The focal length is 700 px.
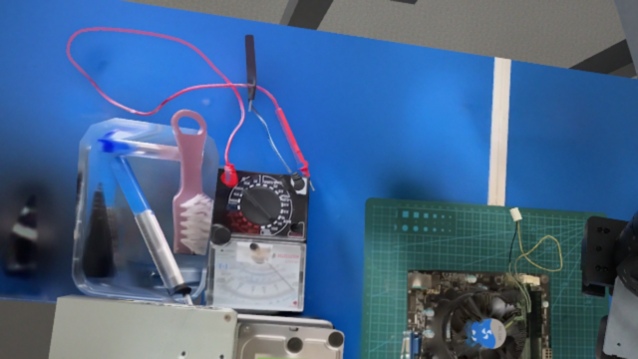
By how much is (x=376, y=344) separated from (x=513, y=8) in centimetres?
114.7

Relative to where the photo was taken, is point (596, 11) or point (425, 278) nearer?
point (425, 278)

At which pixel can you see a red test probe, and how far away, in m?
(292, 142), 0.769 m

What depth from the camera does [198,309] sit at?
603 millimetres

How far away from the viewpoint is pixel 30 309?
25.81 inches

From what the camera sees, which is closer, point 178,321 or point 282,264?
point 178,321

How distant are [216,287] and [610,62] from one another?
28.29 inches

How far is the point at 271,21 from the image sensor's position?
5.070ft

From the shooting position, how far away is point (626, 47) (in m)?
1.039

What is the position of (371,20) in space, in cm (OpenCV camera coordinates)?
(11.9, -36.1, 159.2)

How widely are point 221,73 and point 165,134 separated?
0.098m

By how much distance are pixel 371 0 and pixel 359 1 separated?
0.029 m

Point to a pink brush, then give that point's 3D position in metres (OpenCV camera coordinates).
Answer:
[186,238], at (-0.133, 0.060, 0.707)

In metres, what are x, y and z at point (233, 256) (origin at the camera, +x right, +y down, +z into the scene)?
(-0.088, 0.080, 0.725)

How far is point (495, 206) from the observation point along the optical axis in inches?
32.06

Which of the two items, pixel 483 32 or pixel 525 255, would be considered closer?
pixel 525 255

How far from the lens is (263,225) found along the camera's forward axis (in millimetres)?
735

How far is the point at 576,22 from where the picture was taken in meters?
1.696

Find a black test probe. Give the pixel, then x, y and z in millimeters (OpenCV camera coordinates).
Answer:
[250,76], at (-74, -113, 765)

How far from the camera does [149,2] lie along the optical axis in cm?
149.7
